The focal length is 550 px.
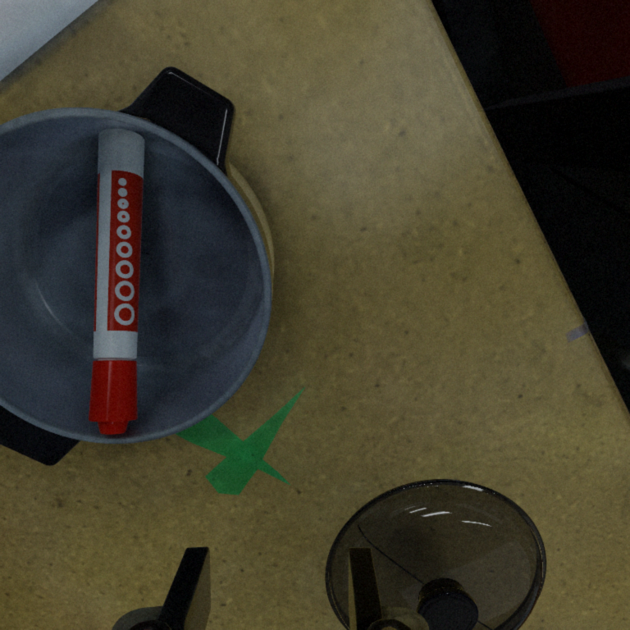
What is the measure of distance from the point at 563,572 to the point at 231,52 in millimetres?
324

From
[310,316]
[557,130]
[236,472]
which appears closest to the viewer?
[310,316]

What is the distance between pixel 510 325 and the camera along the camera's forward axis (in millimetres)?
267

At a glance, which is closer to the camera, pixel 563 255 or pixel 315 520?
pixel 315 520

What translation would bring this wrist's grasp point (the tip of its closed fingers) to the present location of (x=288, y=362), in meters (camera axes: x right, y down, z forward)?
(-0.002, -0.059, 0.095)

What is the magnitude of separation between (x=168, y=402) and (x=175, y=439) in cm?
5.5

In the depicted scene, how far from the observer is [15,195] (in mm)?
231

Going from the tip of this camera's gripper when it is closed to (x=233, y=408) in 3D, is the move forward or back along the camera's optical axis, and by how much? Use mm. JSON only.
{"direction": "forward", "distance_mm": 102}

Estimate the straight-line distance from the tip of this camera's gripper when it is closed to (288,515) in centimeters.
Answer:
12.5

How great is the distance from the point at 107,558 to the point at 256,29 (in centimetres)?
28.2

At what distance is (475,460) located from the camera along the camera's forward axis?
0.951ft

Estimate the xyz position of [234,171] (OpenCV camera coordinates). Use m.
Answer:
(-0.034, -0.060, 0.227)

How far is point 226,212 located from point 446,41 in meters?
0.118

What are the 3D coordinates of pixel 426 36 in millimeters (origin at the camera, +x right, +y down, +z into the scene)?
(47, -116, 228)

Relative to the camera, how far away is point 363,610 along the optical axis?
14.1 centimetres

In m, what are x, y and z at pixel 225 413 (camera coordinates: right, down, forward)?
(-0.046, 0.050, 0.280)

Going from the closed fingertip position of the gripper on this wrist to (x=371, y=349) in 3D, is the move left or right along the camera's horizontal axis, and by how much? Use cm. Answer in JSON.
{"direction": "right", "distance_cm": 3.9}

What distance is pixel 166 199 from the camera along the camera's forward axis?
0.243m

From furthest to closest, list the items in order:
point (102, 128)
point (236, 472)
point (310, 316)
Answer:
1. point (236, 472)
2. point (310, 316)
3. point (102, 128)

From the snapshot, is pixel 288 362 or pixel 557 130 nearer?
pixel 288 362

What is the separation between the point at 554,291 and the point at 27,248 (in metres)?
0.247

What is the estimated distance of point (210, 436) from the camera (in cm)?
28.3

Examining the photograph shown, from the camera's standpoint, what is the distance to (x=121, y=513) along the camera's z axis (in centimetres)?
29.7

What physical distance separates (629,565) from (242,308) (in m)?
0.264

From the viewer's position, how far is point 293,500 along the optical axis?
0.971 feet

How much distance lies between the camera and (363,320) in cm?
26.6
